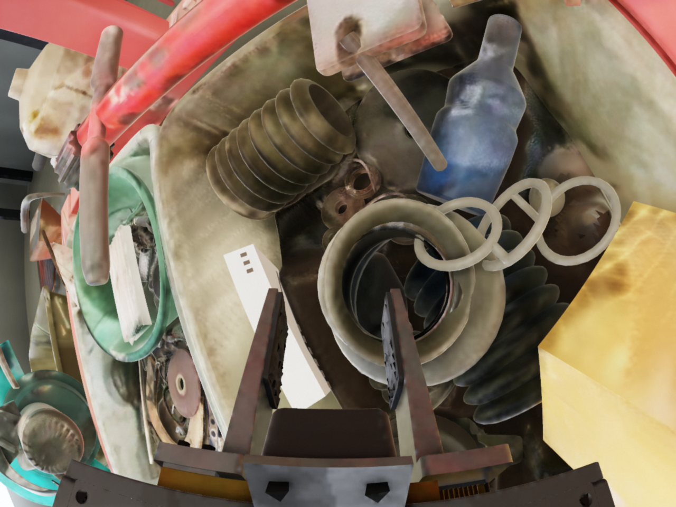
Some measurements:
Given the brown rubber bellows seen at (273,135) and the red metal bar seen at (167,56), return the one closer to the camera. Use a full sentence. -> Between the brown rubber bellows seen at (273,135) and the red metal bar seen at (167,56), the one more in the foreground is the red metal bar.
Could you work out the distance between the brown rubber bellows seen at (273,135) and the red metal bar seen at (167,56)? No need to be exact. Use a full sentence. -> The brown rubber bellows seen at (273,135) and the red metal bar seen at (167,56) sit about 4 inches from each other.
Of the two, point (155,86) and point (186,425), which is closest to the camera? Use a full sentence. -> Between point (155,86) and point (186,425), the lens is nearest to point (155,86).
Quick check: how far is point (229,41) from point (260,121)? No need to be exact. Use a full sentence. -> The distance of point (229,41) from point (260,121) is about 4 inches.
